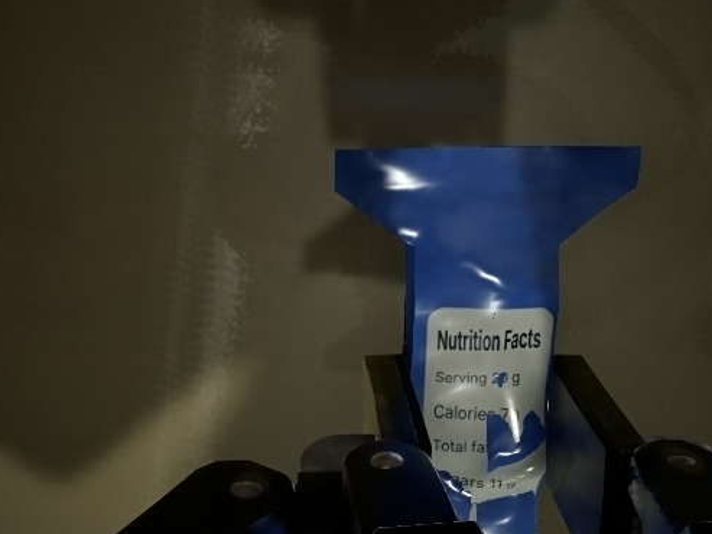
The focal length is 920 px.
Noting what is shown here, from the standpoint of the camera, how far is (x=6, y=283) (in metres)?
0.213

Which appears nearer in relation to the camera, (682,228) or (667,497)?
(667,497)

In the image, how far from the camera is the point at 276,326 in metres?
0.220

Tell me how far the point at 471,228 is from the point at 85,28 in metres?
0.101

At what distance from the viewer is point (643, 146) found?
21.1 centimetres

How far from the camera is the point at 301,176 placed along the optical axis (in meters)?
0.209

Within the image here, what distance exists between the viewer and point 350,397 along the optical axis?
22.6 cm

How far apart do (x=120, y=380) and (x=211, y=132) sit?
0.212 ft

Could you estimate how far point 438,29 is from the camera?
202 millimetres

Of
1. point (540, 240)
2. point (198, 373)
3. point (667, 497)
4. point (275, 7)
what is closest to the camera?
point (667, 497)

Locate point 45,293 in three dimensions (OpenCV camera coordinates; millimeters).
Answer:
(-73, 6, 214)

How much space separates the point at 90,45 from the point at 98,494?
11.0cm

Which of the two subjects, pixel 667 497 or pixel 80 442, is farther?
pixel 80 442

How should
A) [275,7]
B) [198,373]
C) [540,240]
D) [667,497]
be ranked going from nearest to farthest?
[667,497], [540,240], [275,7], [198,373]

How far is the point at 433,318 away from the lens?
0.153 m

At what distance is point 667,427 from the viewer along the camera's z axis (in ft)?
0.763

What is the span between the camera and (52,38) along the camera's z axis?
0.649ft

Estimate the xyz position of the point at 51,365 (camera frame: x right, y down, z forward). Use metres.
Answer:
(-0.073, 0.024, 0.220)

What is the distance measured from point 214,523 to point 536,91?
13.5 centimetres

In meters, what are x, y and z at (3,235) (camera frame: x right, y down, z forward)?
(-0.081, -0.007, 0.210)

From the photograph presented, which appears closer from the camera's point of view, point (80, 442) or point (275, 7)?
point (275, 7)

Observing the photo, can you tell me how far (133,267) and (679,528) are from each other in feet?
0.469

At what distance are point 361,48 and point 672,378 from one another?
0.364 ft
